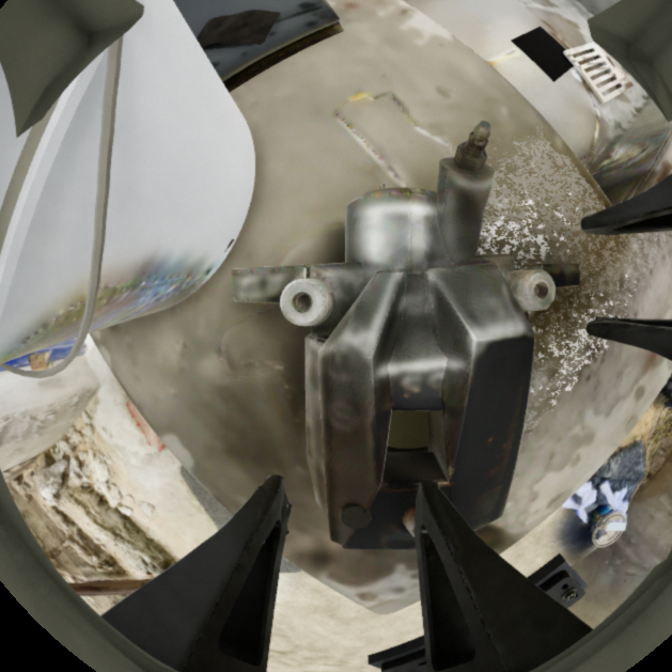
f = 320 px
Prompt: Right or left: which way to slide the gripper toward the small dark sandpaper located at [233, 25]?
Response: Left

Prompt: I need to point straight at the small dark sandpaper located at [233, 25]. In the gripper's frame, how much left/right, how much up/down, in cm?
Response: Left: 9cm / up: 22cm

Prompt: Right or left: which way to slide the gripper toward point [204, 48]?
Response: Left

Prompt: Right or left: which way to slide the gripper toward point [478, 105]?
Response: Right

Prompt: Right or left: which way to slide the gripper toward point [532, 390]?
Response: Right

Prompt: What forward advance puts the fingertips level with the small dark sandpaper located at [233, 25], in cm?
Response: About 15cm

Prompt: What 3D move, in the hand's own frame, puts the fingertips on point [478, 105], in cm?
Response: Right: 8cm / up: 15cm / forward: 14cm

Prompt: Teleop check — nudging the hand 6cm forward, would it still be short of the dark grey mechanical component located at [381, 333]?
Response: Nope

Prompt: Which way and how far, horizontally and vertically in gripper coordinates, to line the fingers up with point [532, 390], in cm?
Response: Right: 11cm / down: 2cm

